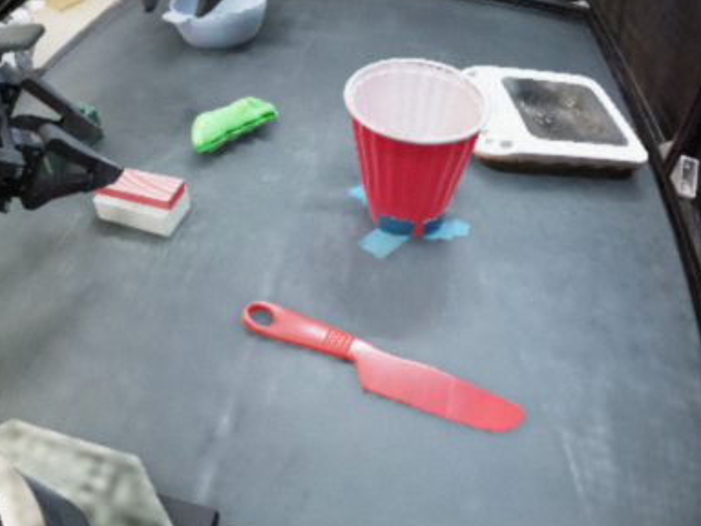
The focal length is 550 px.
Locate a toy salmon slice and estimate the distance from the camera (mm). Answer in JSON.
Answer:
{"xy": [172, 190], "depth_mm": 403}

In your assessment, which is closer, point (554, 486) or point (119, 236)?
point (554, 486)

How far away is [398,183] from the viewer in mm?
373

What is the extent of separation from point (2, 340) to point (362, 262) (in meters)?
0.275

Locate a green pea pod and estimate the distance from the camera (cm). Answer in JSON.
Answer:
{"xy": [240, 110], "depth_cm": 48.1}

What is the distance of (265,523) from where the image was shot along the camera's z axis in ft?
0.911

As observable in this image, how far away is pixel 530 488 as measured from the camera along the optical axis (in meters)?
0.299

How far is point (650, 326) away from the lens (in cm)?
38.5

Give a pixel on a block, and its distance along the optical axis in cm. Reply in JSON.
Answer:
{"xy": [141, 214], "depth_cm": 40.5}

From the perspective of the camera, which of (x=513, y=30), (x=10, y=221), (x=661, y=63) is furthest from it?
(x=513, y=30)

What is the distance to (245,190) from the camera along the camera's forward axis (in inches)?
17.92

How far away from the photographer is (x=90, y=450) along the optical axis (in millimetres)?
262

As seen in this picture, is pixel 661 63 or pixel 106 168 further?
pixel 661 63

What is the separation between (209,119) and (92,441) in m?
0.291

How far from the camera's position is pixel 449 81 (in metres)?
0.393

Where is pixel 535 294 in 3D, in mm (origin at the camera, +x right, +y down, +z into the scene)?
(139, 22, 398)

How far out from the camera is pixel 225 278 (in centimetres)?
39.1

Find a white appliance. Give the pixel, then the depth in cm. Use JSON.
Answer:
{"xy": [533, 125], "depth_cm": 49.0}

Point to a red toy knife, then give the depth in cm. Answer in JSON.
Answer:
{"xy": [457, 399], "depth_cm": 33.5}

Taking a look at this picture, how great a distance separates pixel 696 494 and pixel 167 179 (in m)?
0.449

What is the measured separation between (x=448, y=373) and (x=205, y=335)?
16.3cm

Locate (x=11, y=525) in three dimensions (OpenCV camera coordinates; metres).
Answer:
(-0.127, 0.099, 0.164)
